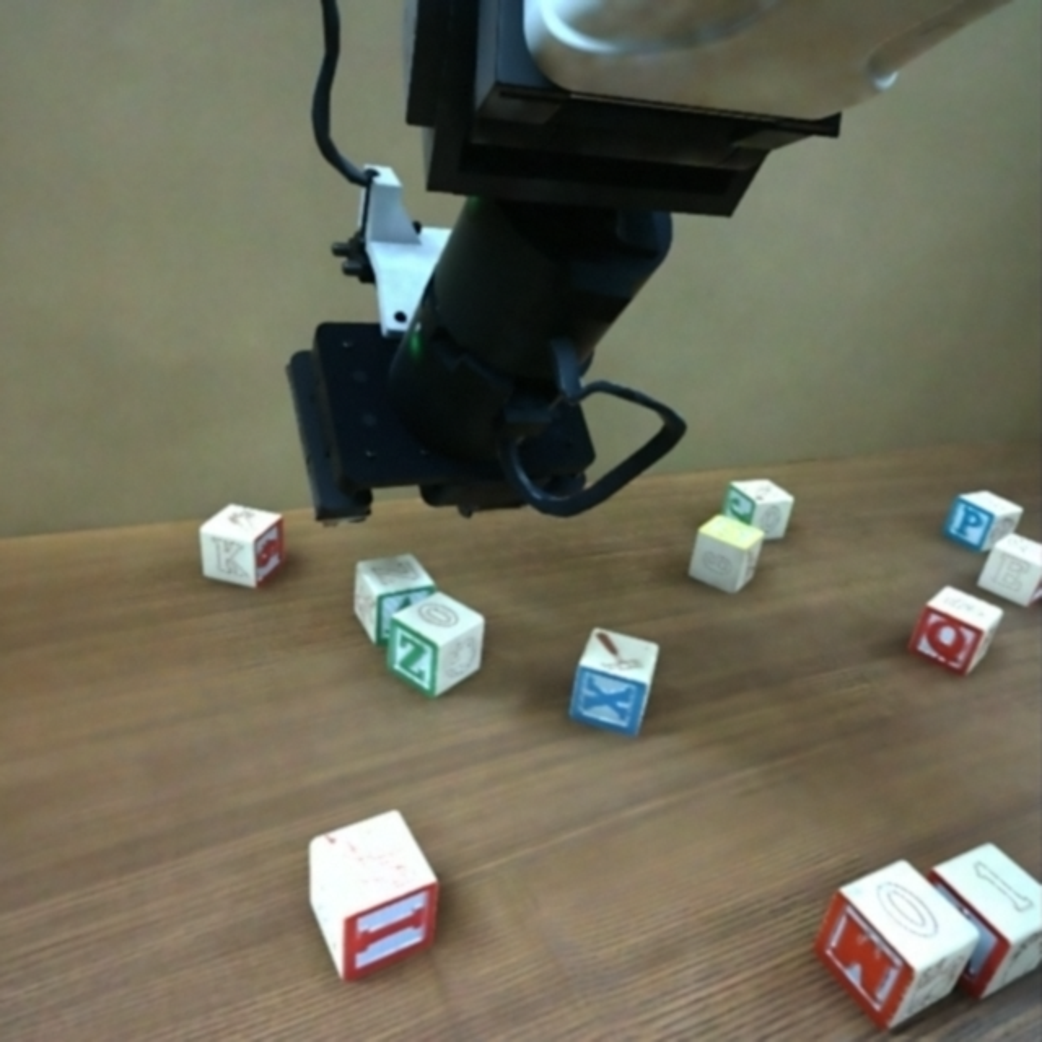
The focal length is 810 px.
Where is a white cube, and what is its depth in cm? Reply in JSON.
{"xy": [393, 914], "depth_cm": 23.9}
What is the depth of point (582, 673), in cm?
34.5
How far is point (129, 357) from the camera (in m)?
0.424
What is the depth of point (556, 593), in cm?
44.8
